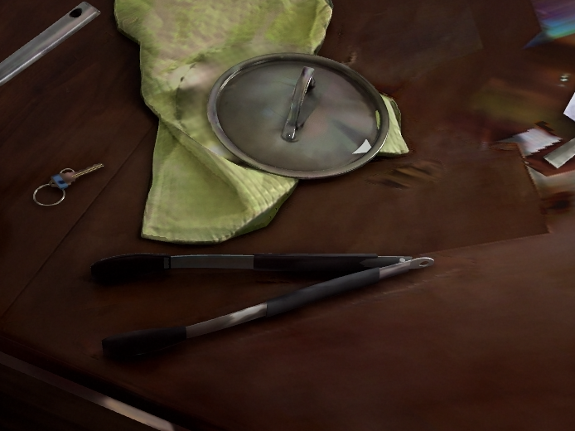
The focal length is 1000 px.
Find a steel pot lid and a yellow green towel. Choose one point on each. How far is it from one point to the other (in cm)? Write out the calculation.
Steel pot lid: pixel (321, 106), depth ~ 107.0 cm
Yellow green towel: pixel (201, 29), depth ~ 115.2 cm
Gap in the image plane ~ 16.7 cm
Depth gap = 115.2 - 107.0 = 8.2 cm
Straight-line distance = sqrt(gap in the image plane**2 + depth gap**2) = sqrt(16.7**2 + 8.2**2) = 18.6 cm
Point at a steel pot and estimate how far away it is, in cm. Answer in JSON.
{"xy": [85, 11], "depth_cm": 101.2}
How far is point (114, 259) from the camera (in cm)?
89.1
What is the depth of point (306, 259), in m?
0.921
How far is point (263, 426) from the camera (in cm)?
81.5
